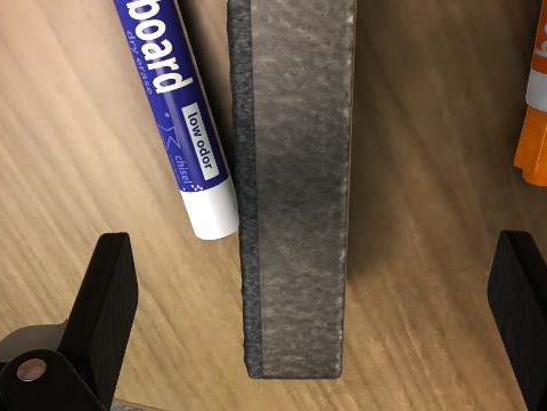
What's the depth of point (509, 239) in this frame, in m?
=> 0.143
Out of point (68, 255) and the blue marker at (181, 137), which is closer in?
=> blue marker at (181, 137)
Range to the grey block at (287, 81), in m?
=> 0.156
